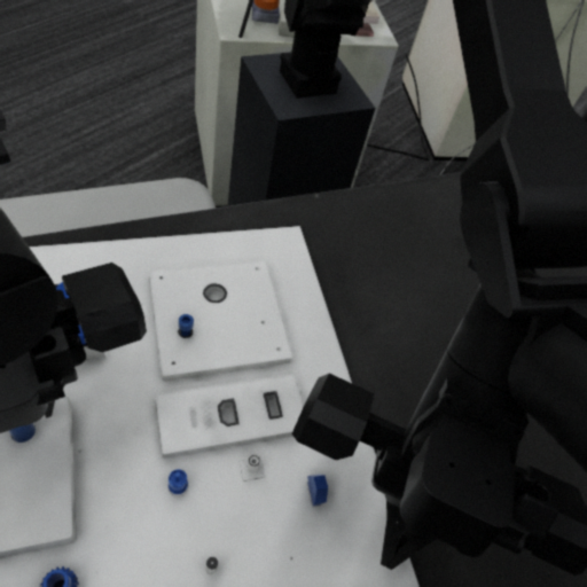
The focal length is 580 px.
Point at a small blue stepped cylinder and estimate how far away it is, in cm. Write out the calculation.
Pixel: (175, 485)
Endpoints: (178, 469), (178, 494)
Size in the image = 494 - 469 = 25 px
True size ≈ 1.9 cm
Depth = focal length * true size / size in the image = 580 * 1.9 / 25 = 44.1 cm
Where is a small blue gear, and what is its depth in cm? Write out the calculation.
Pixel: (69, 578)
Endpoints: (45, 576), (76, 576)
Size in the image = 76 - 45 = 31 px
True size ≈ 2.0 cm
Depth = focal length * true size / size in the image = 580 * 2.0 / 31 = 37.4 cm
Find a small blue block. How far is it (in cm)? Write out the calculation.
Pixel: (314, 480)
Endpoints: (315, 474), (322, 503)
Size in the image = sqrt((322 - 315)^2 + (503 - 474)^2) = 30 px
True size ≈ 2.3 cm
Depth = focal length * true size / size in the image = 580 * 2.3 / 30 = 44.5 cm
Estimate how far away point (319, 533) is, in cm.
42.6
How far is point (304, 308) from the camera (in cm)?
54.5
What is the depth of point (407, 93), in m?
2.112
